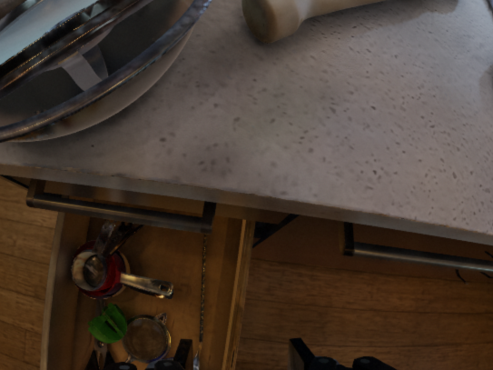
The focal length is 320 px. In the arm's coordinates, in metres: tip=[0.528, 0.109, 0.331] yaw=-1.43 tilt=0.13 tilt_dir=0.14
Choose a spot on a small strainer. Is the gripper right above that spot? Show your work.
Small strainer: at (140, 335)
Where the gripper would land: (227, 303)
Gap right in the image ≈ -0.129 m
Gap up in the image ≈ -0.047 m
Image right, in the arm's axes = (cos(yaw), sin(yaw)) = (cos(-1.43), sin(-1.43)) = (0.140, -0.990)
Image up, in the arm's axes = (-sin(yaw), cos(yaw)) = (0.990, 0.140)
Move = gap right × image right + gap up × image up = -0.129 × (0.140, -0.990) + (-0.047) × (0.990, 0.140) = (-0.065, 0.121) m
Goal = tip + move = (0.528, 0.109) + (-0.065, 0.121) = (0.463, 0.230) m
Length of the move = √((-0.065)² + 0.121²) = 0.137 m
Lined up (within 0.02 m)? 0.137 ≥ 0.02, so no
